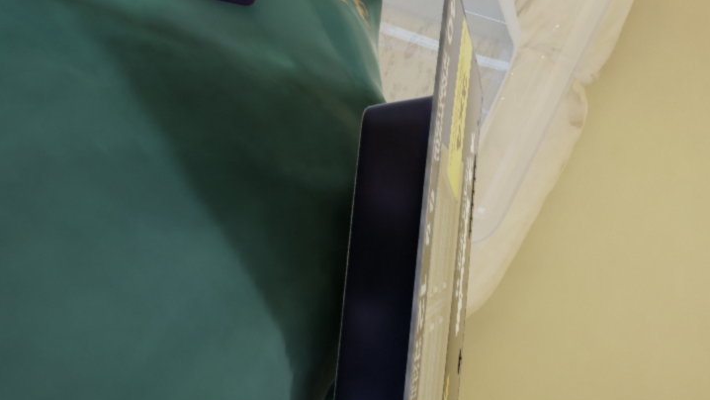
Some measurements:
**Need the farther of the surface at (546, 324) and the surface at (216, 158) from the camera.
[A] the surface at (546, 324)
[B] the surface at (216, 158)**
[A]

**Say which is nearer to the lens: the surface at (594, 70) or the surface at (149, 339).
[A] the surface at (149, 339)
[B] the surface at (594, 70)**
[A]

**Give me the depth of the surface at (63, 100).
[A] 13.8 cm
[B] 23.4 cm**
[A]

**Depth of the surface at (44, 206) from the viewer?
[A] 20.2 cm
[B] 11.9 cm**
[B]

